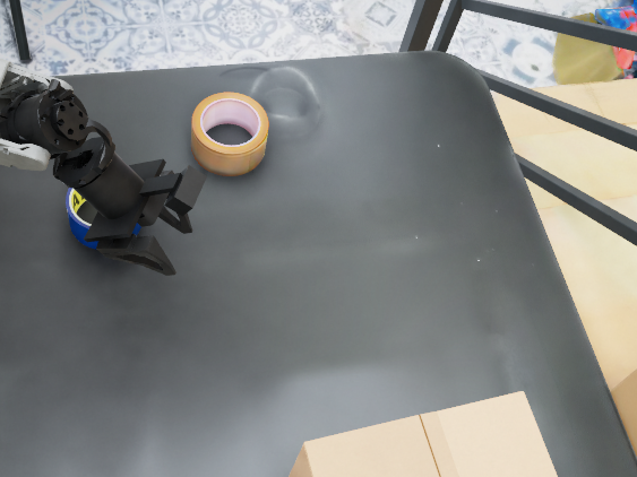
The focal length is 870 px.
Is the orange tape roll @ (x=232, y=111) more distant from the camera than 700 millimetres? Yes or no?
Yes
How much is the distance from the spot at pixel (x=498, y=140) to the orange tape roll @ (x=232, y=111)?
393 millimetres
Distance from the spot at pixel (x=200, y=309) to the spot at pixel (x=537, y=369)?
432 millimetres
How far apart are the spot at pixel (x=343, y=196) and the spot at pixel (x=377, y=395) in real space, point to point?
285 millimetres
